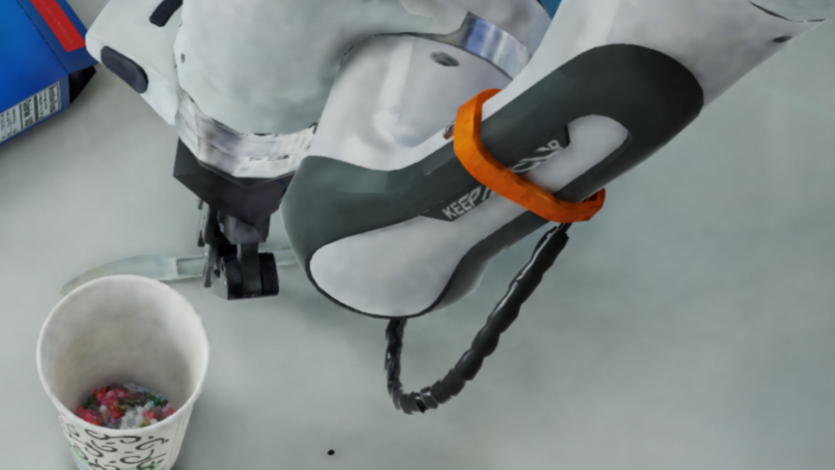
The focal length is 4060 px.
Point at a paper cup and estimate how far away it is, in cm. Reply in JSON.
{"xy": [92, 348], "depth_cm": 213.9}
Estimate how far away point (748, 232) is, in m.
2.239
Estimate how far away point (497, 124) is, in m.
1.801
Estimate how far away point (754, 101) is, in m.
2.275
